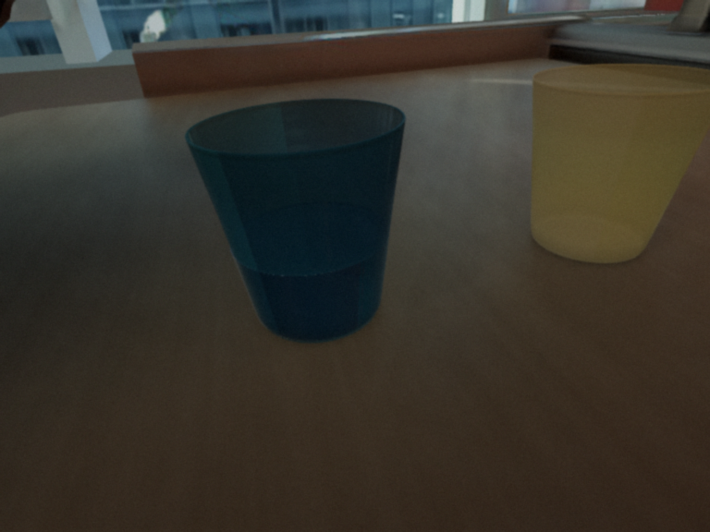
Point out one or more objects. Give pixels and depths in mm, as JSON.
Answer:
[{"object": "blue plastic cup", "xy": [318, 257], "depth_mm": 147}, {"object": "yellow plastic cup", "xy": [599, 132], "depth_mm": 176}]

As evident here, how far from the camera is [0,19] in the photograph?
333mm

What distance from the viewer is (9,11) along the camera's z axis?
1.121 ft
